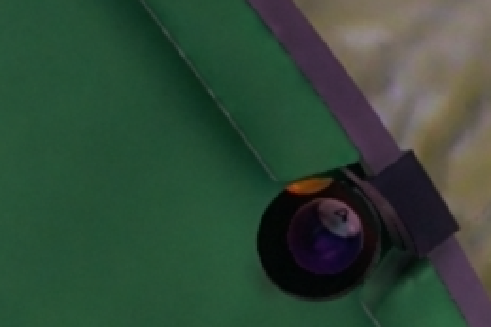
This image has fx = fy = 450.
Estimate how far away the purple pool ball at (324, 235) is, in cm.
14.2
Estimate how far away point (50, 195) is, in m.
0.12
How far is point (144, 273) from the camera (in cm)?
12.2
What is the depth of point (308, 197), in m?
0.16
